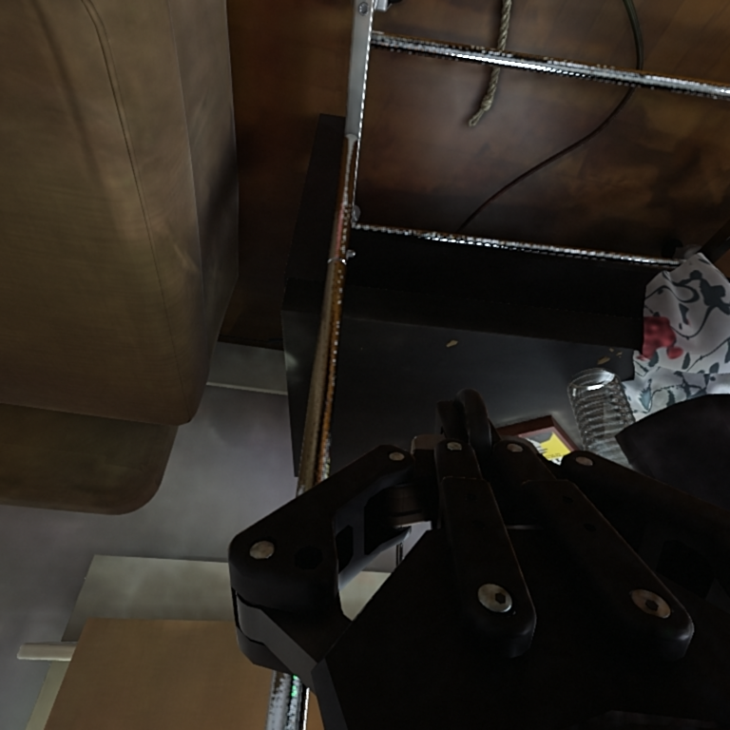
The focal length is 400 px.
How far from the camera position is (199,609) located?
33.63 inches

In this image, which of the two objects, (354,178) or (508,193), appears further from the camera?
(508,193)

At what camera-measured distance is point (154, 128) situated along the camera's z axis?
31.1 centimetres

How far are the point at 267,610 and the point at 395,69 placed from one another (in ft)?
2.479

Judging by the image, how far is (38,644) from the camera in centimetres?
71.9

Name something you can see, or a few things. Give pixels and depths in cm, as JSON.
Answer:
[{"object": "clothes rack", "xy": [358, 67], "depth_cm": 53.3}]

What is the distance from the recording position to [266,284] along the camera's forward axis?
3.370 feet

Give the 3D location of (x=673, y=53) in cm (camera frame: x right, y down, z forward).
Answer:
(46.3, -46.7, 59.6)

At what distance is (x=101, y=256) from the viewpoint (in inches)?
14.54

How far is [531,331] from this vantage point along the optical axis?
45.6 cm

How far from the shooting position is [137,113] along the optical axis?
0.288 meters

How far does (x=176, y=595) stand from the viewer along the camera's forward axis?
2.823ft

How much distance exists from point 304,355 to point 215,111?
0.370 meters

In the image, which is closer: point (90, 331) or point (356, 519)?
point (356, 519)

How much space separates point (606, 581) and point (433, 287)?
0.666m

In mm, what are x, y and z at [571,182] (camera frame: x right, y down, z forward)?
(399, -353, 767)

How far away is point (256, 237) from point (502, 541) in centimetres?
92.9
